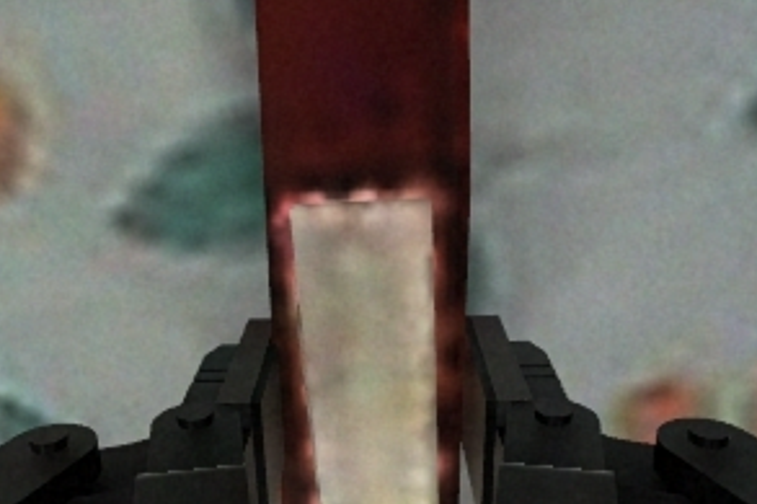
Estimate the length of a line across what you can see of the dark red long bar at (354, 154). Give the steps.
Real span ≈ 3.1 cm
Edge pixels: (263, 155), (469, 153)
Apparent span = √((469 - 263)² + (155 - 153)²) = 206 px
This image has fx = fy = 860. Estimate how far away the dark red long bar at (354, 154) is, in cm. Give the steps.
Depth = focal length · real span / apparent span = 860 · 3.1 / 206 = 12.9 cm
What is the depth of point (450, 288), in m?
0.137
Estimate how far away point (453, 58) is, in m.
0.122
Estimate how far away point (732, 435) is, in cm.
10.8
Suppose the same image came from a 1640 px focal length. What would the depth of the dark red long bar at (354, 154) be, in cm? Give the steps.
Depth = focal length · real span / apparent span = 1640 · 3.1 / 206 = 24.7 cm
